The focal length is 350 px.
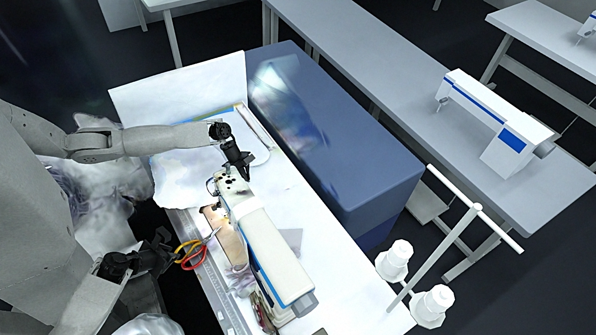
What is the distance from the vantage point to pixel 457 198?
2341 millimetres

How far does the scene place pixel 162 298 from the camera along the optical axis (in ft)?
5.764

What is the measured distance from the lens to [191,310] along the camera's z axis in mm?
1793

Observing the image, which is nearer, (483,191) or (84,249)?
(84,249)

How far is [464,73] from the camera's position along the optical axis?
1.591 meters

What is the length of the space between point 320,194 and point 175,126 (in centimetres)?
66.4

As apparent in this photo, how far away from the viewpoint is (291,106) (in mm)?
1759

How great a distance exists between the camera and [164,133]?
46.87 inches

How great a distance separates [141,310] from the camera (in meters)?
1.538

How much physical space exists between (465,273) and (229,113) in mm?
1584

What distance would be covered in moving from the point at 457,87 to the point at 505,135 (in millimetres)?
290

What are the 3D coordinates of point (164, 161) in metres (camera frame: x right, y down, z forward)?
(-0.544, -0.026, 1.437)

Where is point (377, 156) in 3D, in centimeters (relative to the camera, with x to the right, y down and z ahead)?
(35.6, -4.9, 158.1)

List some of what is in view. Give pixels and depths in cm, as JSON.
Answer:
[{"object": "white band", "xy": [235, 210], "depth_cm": 105.9}]

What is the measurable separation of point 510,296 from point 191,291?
5.696 feet

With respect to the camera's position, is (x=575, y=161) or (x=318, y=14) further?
(x=318, y=14)

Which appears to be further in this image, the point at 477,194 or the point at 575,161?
the point at 575,161

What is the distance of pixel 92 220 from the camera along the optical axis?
1570mm
